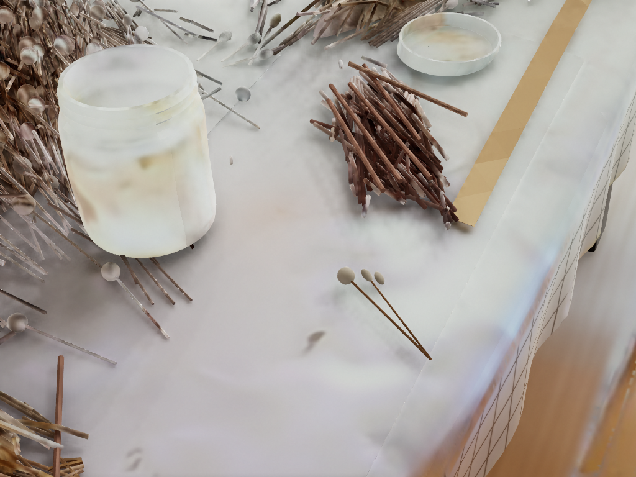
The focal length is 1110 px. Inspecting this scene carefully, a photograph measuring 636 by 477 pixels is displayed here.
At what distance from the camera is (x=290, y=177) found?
54.6 centimetres

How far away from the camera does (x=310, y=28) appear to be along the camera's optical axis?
0.66 metres

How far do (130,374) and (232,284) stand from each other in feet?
0.21

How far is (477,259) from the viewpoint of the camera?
507mm

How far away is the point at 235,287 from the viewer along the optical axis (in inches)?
19.10

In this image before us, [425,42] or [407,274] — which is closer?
[407,274]

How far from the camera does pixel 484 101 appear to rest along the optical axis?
23.45 inches

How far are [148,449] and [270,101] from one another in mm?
242

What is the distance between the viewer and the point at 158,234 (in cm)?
48.6

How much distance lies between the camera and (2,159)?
514 mm

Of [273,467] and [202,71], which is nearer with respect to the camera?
[273,467]

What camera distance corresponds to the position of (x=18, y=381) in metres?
0.45

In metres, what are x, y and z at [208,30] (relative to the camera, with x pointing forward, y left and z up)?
(0.650, 0.064, 0.122)

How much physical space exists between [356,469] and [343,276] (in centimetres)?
9.3

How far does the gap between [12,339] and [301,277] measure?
12.6cm

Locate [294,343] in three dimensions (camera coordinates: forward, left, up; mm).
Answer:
(461, 10, -44)
